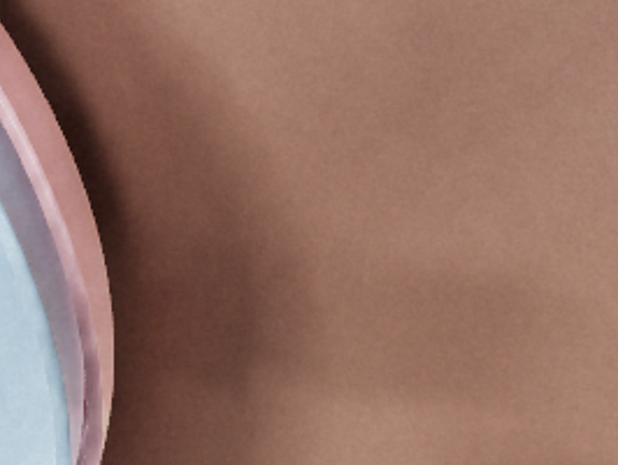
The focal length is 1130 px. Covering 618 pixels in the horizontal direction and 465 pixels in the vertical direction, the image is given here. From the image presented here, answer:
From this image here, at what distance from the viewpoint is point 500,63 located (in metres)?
0.168

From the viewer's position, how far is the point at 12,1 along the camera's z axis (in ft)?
0.690

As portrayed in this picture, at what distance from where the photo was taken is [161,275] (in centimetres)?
22.4

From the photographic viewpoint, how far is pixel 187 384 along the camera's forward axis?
0.235 meters

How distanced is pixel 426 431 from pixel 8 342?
90 millimetres

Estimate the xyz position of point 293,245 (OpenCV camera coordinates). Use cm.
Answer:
(-0.3, 0.2, 20.4)

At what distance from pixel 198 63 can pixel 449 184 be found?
0.161 feet

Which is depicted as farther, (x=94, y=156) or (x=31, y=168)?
(x=94, y=156)

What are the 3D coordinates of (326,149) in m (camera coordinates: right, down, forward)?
(0.003, -0.014, 0.191)

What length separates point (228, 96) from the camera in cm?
19.6

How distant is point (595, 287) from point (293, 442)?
77 mm

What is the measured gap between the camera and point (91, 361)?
7.97 inches

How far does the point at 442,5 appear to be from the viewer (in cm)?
16.8

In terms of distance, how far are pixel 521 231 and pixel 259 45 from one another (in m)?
0.053

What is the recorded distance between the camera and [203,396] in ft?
0.768
